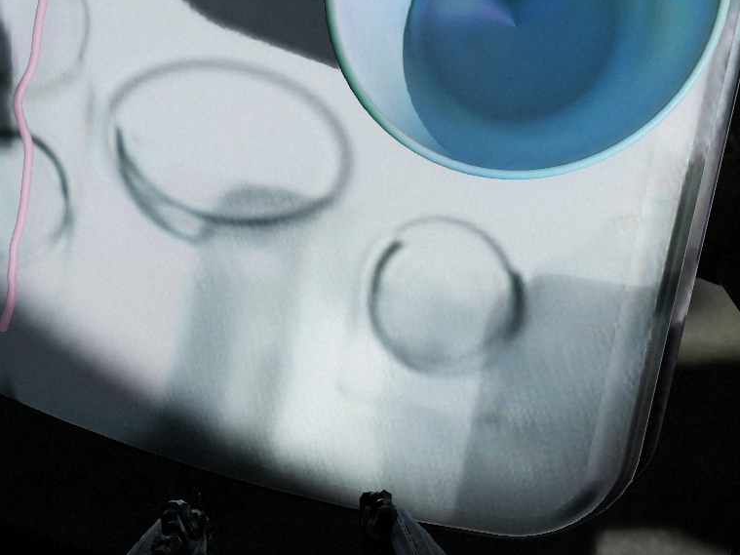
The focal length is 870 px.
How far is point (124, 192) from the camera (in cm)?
28.2
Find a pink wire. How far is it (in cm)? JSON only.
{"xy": [38, 15], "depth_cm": 27.8}
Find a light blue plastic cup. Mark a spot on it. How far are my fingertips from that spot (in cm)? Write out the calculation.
Where the fingertips would meet: at (284, 549), depth ≈ 9.6 cm
Light blue plastic cup: at (486, 34), depth ≈ 24.6 cm
Forward = object depth − fingertip depth = 24.6 − 9.6 = 15.0 cm
Right of the fingertips ≈ 5.5 cm
Down from the fingertips ≈ -8.7 cm
Total distance = √(forward² + right² + down²) = √(15.0² + 5.5² + (-8.7)²) = 18.2 cm
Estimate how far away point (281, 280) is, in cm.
27.2
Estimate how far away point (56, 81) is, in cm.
28.4
